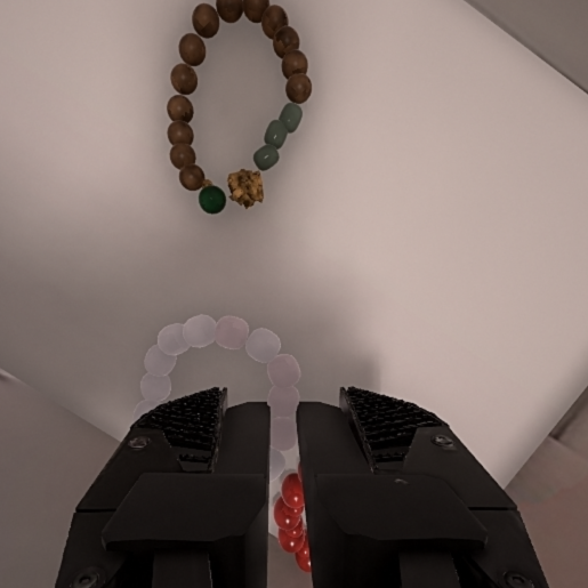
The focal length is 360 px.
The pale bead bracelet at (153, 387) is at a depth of 14.0 cm.
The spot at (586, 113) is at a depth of 14.7 cm.
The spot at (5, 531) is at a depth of 9.4 cm.
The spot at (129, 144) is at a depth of 13.9 cm.
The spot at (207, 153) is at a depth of 14.0 cm.
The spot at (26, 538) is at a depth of 9.6 cm.
